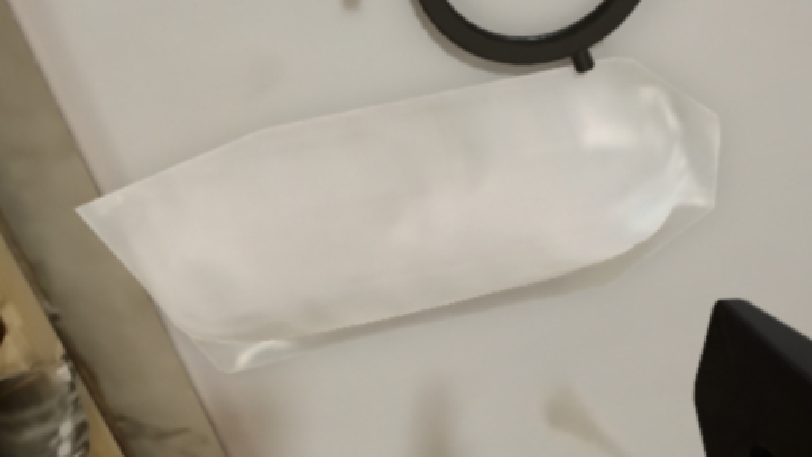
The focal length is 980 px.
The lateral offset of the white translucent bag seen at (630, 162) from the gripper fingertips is 6.6 centimeters right.
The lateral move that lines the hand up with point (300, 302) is 1.3 centimeters left.
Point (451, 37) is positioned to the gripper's right.
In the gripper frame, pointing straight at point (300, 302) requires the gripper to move down.
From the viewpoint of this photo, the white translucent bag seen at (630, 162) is 23.2 centimeters away.
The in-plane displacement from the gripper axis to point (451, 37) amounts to 2.3 centimeters right and 2.4 centimeters down.
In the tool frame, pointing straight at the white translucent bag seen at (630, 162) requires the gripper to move down.
